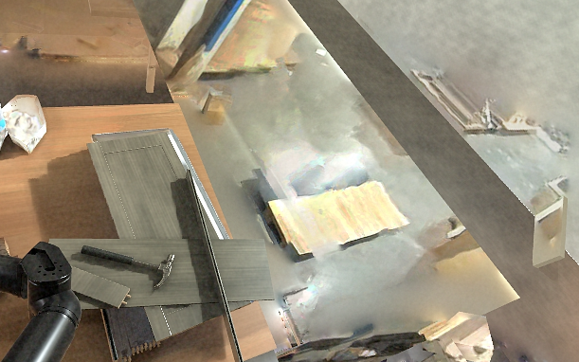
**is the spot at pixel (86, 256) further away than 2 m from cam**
No.

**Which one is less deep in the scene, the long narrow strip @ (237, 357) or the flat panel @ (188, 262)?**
long narrow strip

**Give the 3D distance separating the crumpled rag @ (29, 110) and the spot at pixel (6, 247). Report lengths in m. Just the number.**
0.61

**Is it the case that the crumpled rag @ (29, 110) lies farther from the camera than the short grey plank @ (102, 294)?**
Yes.

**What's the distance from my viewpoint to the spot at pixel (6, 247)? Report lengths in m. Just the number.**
1.23

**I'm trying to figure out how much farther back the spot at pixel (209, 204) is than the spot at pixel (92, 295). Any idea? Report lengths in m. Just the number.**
0.41

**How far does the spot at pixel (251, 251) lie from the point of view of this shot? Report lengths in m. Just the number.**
1.35

